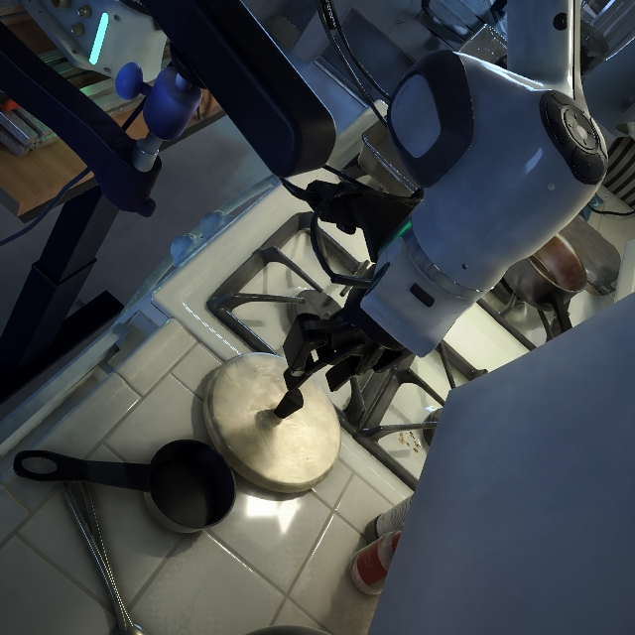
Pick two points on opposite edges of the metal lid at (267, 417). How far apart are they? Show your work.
Real size ≈ 16.0 cm
Endpoints: (218, 368), (327, 477)
Size in pixels = √((327 − 218)² + (477 − 368)²) = 154 px
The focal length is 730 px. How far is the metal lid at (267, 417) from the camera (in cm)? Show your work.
Depth = focal length × real size ÷ size in pixels = 730 × 16.0 ÷ 154 = 75.8 cm
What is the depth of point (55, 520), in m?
0.60
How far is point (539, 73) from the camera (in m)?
0.62
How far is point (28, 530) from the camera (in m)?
0.59
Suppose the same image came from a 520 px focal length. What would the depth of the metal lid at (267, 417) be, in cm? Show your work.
Depth = focal length × real size ÷ size in pixels = 520 × 16.0 ÷ 154 = 54.0 cm
